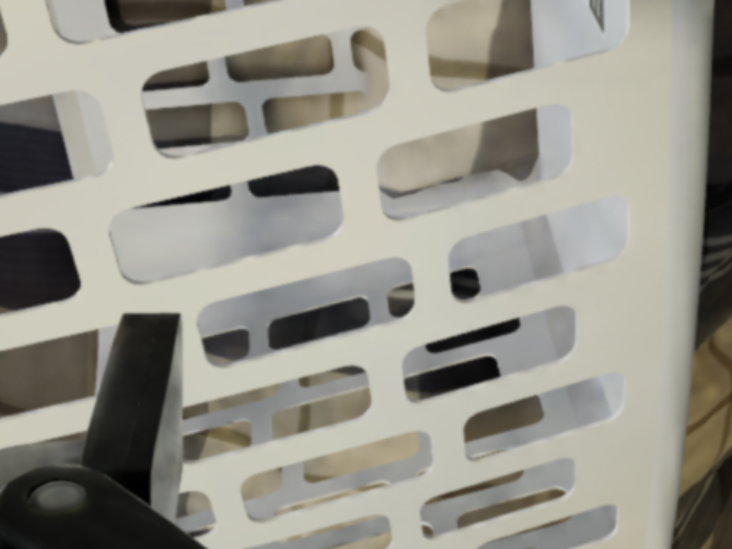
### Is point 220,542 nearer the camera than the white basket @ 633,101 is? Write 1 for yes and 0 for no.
0

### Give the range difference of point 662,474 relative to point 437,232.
by 9.3 cm

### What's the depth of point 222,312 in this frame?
Roughly 71.2 cm from the viewpoint.

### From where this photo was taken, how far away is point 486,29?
Maybe 62.9 cm.

